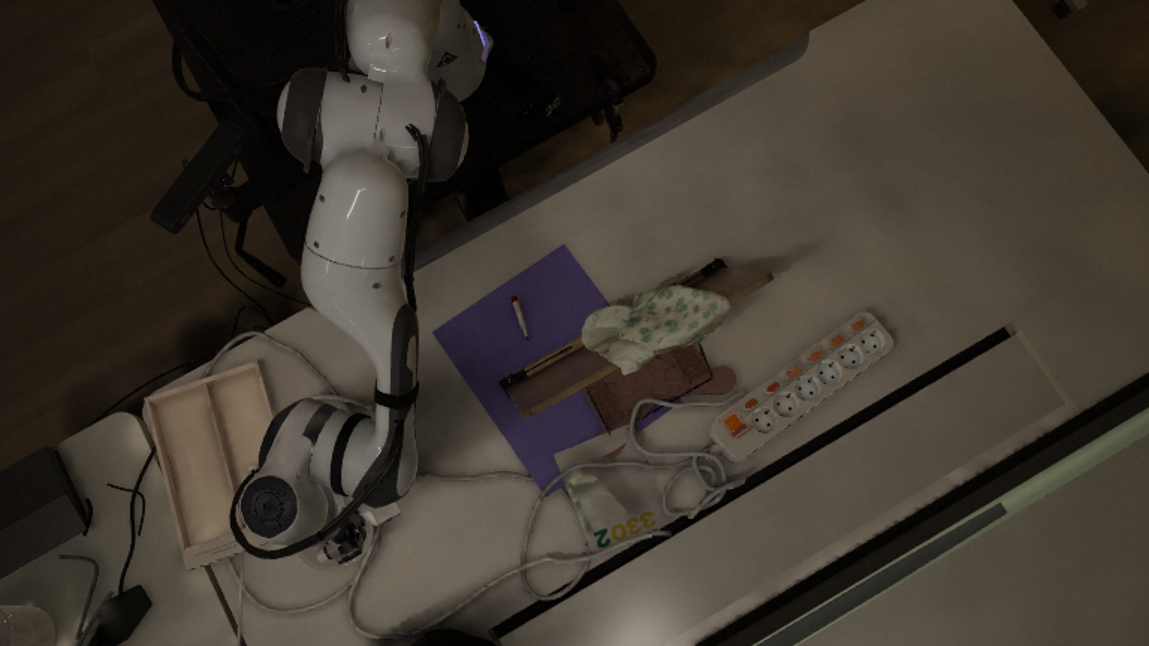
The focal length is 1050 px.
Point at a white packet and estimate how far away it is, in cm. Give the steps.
Pixel: (630, 503)
Endpoints: (577, 514), (656, 483)
Apparent size = √((656 - 577)² + (514 - 483)²) = 85 px
Real size ≈ 13.0 cm
Depth = focal length × real size / apparent size = 1050 × 13.0 / 85 = 160.6 cm
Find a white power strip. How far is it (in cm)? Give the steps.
Pixel: (850, 352)
Endpoints: (781, 369), (810, 409)
Apparent size = √((810 - 781)² + (409 - 369)²) = 49 px
Real size ≈ 7.5 cm
Depth = focal length × real size / apparent size = 1050 × 7.5 / 49 = 160.7 cm
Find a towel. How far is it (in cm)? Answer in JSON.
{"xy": [635, 341], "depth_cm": 142.0}
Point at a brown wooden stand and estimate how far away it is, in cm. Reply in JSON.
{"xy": [660, 382], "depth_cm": 165.0}
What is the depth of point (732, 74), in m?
2.573
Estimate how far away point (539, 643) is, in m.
1.562
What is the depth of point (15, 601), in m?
1.620
